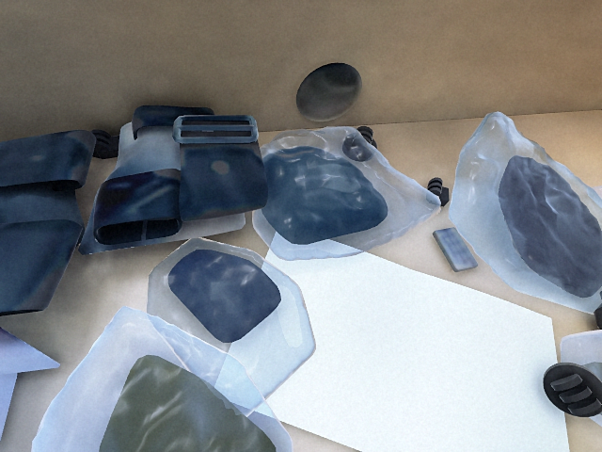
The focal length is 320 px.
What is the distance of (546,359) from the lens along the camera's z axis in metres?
0.200

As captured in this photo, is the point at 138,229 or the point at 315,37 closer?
the point at 138,229

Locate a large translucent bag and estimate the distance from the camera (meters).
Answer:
(524, 244), 0.212 meters

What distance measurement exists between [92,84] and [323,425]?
0.801 ft

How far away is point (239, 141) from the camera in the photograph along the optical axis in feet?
0.618

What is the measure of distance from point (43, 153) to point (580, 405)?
12.76 inches

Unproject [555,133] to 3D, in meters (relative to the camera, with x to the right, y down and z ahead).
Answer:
(0.261, -0.095, 0.327)

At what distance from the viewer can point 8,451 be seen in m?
0.146

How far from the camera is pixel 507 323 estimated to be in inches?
8.15

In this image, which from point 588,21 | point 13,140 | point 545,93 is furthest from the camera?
point 545,93

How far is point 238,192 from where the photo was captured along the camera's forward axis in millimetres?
168

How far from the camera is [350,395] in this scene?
0.173 meters

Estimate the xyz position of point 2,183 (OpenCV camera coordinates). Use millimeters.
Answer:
(-156, -22, 166)

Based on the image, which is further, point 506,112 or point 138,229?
point 506,112

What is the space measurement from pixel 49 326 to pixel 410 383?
20.3 centimetres

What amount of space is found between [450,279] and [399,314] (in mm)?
51

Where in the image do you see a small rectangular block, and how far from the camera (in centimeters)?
(451, 250), 22.9 centimeters

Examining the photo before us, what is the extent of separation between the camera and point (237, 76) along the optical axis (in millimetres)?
222

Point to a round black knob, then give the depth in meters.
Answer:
[567,391], 0.176 meters

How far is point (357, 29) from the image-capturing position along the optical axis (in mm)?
214
